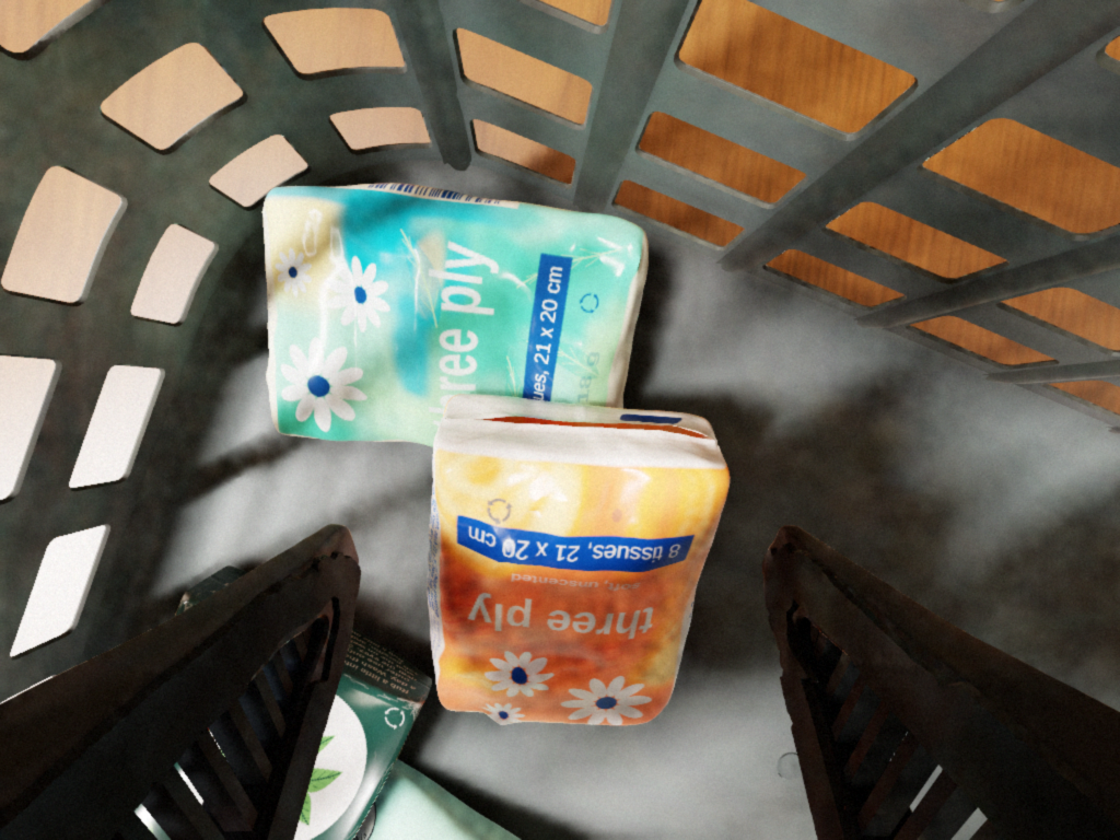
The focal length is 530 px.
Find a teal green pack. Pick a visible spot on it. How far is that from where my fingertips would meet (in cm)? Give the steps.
Where the fingertips would meet: at (561, 561), depth ≈ 9.4 cm
Teal green pack: at (496, 301), depth ≈ 10.0 cm
Ahead = object depth - fingertip depth = 10.0 - 9.4 = 0.6 cm
Right of the fingertips ≈ -1.2 cm
Down from the fingertips ≈ -4.8 cm
Distance = √(ahead² + right² + down²) = √(0.6² + (-1.2)² + (-4.8)²) = 5.0 cm
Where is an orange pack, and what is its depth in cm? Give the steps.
Location: (534, 582)
Edge pixels: (427, 553), (698, 578)
Size in pixels = √((698 - 427)² + (578 - 553)²) = 272 px
True size ≈ 5.2 cm
Distance from the camera = focal length × true size / size in pixels = 530 × 5.2 / 272 = 10.1 cm
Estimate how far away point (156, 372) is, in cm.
15.7
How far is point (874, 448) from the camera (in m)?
0.143
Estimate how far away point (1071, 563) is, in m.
0.149
